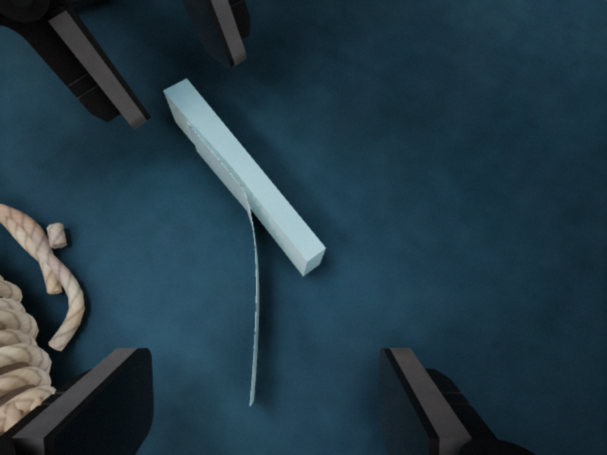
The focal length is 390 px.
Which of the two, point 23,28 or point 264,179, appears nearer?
point 23,28

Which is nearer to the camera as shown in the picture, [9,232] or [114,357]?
[114,357]

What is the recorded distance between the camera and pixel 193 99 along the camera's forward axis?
134mm

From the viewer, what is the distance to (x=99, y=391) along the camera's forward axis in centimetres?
7.4

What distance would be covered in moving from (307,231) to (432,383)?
0.187 ft

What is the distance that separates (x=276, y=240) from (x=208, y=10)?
7.3 centimetres

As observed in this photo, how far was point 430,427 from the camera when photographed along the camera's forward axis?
63 millimetres

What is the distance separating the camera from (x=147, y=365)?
9.5cm

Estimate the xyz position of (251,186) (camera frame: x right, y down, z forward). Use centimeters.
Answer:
(-1.6, -1.3, 12.4)

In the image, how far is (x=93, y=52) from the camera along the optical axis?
0.103 meters

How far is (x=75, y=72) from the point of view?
0.106 metres

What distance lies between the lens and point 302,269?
0.420ft

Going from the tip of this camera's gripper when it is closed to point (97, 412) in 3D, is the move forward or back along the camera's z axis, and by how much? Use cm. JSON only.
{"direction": "back", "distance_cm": 2.3}

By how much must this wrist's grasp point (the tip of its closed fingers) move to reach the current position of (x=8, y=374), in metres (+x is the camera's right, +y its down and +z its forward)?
(-0.065, -0.002, 0.002)

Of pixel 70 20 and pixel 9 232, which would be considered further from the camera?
pixel 9 232

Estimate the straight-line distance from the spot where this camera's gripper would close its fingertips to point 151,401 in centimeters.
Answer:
2.9

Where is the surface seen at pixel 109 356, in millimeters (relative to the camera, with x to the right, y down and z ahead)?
(-44, 29, 89)

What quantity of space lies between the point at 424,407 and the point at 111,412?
6.1cm

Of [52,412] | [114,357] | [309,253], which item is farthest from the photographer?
[309,253]

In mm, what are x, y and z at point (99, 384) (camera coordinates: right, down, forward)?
(-40, 31, 76)

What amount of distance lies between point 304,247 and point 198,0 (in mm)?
80

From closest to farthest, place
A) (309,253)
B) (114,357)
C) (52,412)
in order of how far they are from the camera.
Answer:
(52,412) < (114,357) < (309,253)

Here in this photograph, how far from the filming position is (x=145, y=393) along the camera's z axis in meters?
0.094

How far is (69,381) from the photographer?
0.086 meters

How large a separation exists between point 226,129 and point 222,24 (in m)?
0.031

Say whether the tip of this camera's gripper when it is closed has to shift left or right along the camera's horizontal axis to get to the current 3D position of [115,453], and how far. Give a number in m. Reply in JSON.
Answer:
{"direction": "left", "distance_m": 0.029}

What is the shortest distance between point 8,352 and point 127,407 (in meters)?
0.041
